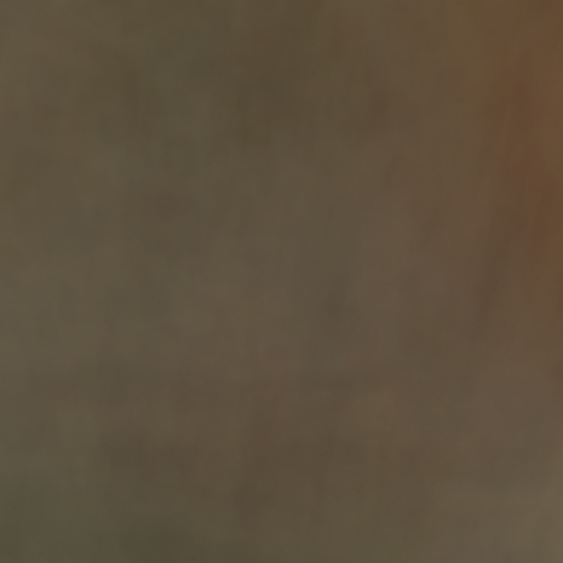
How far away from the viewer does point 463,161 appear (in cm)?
28.8

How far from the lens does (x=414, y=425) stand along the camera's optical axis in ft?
1.13

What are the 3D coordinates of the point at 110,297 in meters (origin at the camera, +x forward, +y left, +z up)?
(0.309, 0.065, -0.007)

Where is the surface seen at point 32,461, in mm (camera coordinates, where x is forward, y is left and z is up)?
(343, 106, -79)

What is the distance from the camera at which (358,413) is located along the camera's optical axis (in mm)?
341

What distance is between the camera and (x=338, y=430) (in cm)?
34.5

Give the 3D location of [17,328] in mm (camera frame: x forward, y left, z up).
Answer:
(313, 101, -19)

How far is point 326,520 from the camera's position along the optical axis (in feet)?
1.21

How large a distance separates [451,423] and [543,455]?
0.185 ft

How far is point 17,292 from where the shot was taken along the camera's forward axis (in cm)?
30.6

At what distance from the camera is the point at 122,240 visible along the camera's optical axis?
0.979 ft

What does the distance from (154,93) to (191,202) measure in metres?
0.04

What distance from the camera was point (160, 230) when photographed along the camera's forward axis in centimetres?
29.7

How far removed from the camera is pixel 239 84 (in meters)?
0.27
